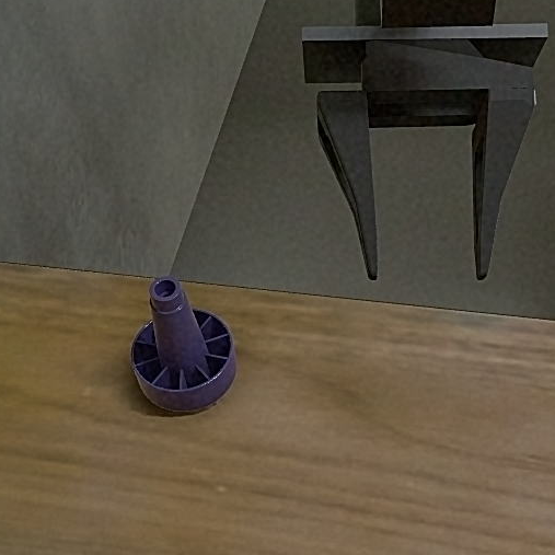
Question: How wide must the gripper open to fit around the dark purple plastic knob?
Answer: around 3.7 centimetres

